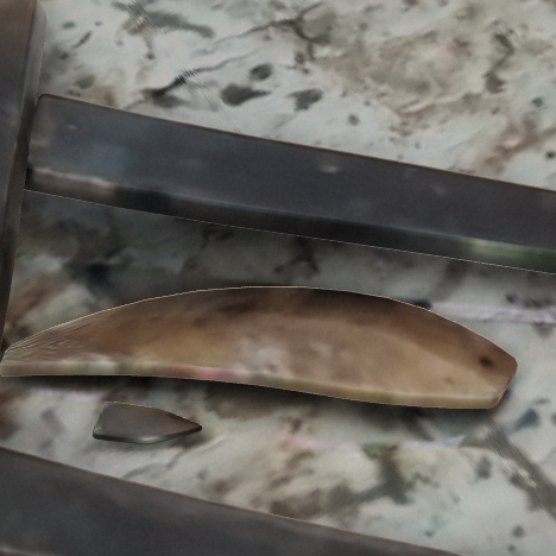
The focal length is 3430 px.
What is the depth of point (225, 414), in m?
1.334
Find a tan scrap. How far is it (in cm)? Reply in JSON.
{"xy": [442, 352], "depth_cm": 133.8}
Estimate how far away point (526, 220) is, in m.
1.352
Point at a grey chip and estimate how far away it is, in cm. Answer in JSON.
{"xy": [141, 424], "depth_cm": 132.7}
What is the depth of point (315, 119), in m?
1.414
